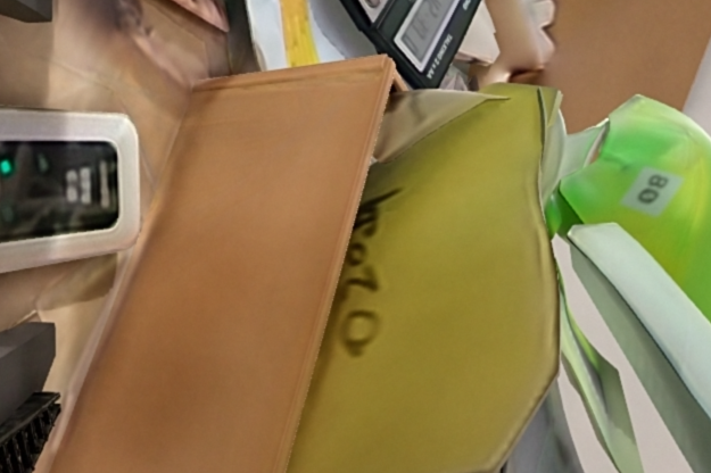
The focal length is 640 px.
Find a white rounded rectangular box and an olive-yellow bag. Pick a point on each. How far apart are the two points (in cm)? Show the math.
White rounded rectangular box: pixel (81, 163), depth: about 25.9 cm
Olive-yellow bag: pixel (396, 395), depth: about 20.1 cm
Offset in the image plane: about 14.0 cm
Depth offset = 25.9 - 20.1 = 5.8 cm
Straight-line distance = sqrt(offset in the image plane^2 + depth offset^2) = sqrt(14.0^2 + 5.8^2) = 15.2 cm
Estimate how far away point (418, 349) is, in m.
0.204
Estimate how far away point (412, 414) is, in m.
0.193
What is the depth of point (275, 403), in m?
0.222
